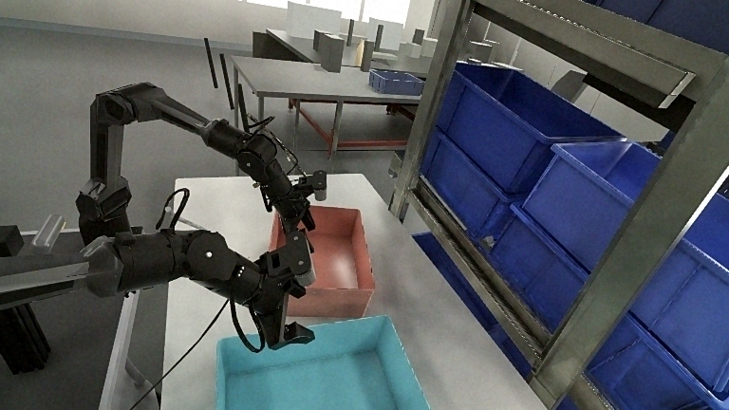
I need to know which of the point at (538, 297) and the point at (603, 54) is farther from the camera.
the point at (538, 297)
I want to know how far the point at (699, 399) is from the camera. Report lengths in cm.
56.9 centimetres
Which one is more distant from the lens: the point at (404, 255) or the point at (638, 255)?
the point at (404, 255)
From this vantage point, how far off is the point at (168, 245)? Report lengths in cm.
36.6 centimetres
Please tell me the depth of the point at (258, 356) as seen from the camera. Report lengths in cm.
62.9 centimetres
